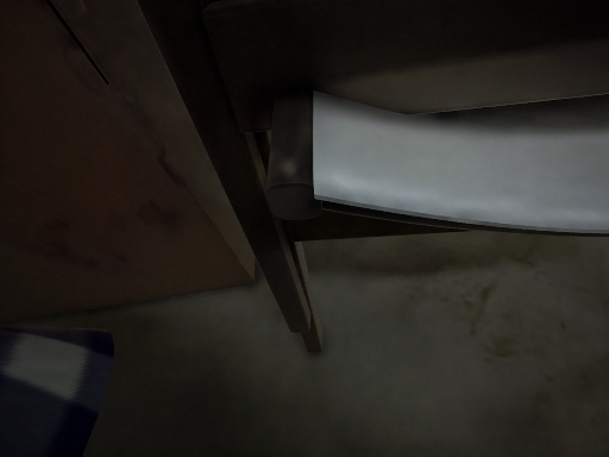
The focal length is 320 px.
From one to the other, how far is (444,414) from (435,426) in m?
0.021

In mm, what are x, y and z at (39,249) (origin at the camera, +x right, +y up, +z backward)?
(-375, -29, -446)

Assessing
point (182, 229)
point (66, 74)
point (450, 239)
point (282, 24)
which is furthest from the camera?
point (450, 239)

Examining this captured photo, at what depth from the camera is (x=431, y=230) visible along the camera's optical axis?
0.278 meters

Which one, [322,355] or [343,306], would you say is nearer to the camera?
[322,355]

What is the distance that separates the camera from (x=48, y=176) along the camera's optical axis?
0.337 meters

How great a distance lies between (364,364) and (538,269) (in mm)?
342

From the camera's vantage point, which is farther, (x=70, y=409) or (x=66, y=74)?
(x=66, y=74)

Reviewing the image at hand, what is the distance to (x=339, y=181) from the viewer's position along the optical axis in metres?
0.130

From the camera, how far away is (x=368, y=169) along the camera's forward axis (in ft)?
0.445

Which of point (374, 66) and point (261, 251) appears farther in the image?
point (261, 251)

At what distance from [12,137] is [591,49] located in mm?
426

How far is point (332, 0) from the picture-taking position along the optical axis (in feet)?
0.413

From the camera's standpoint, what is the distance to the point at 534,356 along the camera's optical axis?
475 mm

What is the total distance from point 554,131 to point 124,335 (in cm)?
68.2

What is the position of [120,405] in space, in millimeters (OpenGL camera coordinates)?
(-306, -294, -525)

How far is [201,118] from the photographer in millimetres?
172

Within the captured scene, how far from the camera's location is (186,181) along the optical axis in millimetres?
370

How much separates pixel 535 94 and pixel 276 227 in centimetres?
17.7

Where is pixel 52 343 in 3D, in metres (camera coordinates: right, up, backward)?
(-0.166, -0.076, -0.208)

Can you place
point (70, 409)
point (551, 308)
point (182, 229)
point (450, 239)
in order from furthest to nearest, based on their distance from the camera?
point (450, 239) → point (551, 308) → point (182, 229) → point (70, 409)

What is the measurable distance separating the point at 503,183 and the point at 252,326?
0.497m

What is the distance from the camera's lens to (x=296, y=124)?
0.463ft
